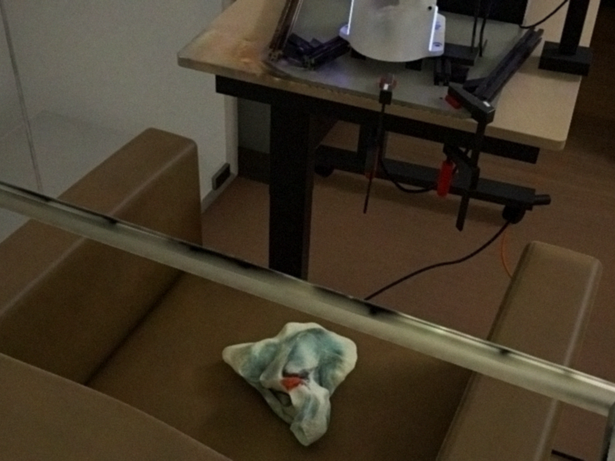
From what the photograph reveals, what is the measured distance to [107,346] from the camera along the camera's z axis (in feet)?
4.202

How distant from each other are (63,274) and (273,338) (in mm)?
329

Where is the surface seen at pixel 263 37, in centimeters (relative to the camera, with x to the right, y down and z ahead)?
(-8.2, -36.4, 151.9)

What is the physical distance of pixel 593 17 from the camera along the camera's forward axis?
1.657 metres

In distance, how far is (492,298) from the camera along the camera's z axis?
2.094 metres

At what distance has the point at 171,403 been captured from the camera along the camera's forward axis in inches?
47.52

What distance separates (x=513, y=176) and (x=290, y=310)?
4.536ft

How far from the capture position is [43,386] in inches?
27.93

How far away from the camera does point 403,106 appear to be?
4.405 feet

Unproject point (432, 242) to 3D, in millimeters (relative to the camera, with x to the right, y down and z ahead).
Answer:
(345, 34, 2261)

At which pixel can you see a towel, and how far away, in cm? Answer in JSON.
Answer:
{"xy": [298, 387], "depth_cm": 112.7}

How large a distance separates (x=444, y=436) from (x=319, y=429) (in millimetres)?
197

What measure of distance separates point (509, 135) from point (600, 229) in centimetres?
116.0

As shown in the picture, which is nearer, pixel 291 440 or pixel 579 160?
pixel 291 440

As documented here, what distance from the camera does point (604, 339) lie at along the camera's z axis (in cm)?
199.4

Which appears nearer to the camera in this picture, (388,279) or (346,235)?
(388,279)

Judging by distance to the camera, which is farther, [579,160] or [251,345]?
[579,160]

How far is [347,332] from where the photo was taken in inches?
52.12
